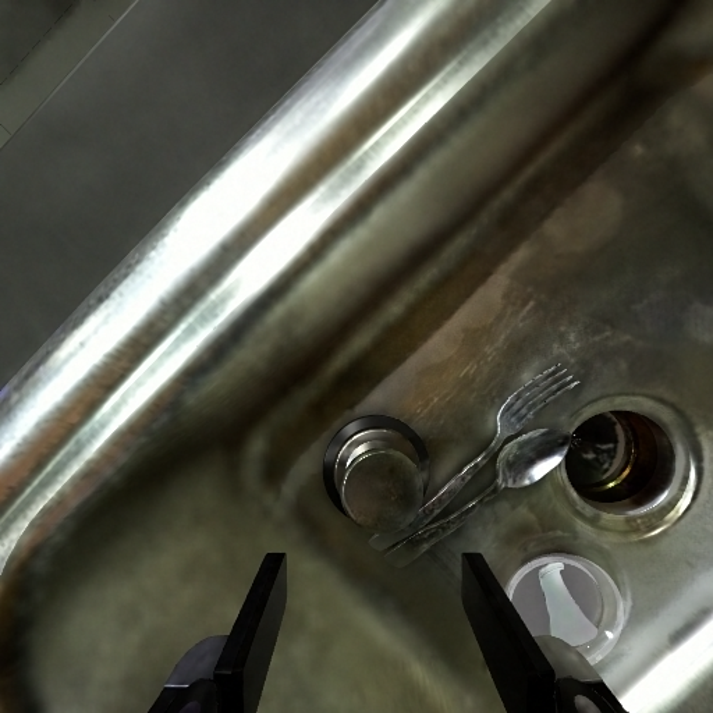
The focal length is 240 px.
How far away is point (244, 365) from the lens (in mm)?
75

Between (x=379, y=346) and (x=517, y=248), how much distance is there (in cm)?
12.9

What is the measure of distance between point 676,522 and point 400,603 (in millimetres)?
226

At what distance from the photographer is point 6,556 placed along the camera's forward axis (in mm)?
63

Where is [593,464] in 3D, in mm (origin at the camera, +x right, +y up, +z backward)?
(232, -105, -233)

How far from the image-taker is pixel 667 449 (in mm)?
198

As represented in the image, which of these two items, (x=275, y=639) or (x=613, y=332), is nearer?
(x=275, y=639)

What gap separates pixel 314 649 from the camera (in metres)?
0.14

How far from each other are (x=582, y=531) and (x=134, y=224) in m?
0.32

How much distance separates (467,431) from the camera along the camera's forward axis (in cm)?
18.8

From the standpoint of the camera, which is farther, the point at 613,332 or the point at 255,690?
the point at 613,332

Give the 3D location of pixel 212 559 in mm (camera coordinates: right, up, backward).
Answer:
(-79, -111, -131)

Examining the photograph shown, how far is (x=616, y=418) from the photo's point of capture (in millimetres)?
227

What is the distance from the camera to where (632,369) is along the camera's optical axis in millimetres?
186

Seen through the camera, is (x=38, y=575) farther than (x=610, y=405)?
No

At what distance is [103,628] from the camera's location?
85 millimetres

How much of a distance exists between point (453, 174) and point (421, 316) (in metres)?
0.11
